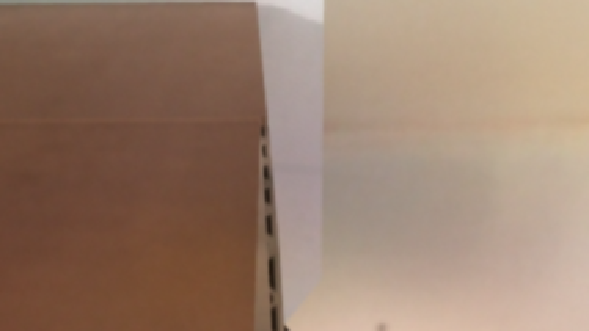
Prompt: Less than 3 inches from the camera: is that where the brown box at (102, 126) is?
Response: No.

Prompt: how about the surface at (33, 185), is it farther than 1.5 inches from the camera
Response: Yes.

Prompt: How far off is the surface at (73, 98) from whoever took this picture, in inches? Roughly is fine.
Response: 4 inches.

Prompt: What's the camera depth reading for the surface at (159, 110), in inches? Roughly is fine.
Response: 4 inches.

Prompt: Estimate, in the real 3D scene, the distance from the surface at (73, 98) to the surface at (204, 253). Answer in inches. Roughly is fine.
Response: 2 inches.

